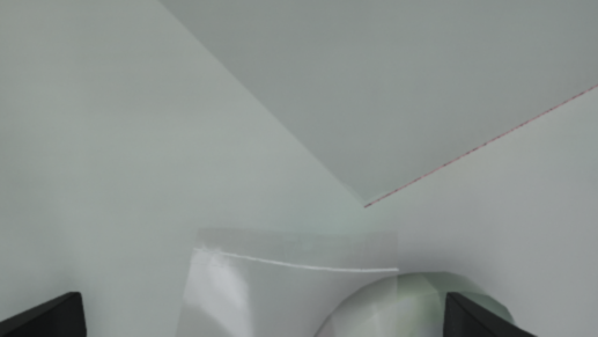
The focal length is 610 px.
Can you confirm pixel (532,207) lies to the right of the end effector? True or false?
True

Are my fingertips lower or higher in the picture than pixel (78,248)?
Lower

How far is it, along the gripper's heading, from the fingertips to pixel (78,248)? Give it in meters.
0.005 meters

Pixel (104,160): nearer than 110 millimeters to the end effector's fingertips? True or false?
True

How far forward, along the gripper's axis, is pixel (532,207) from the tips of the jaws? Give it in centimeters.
3.8 centimeters

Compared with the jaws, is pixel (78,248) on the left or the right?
Left

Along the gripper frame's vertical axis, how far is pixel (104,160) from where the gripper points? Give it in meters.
0.041 meters up

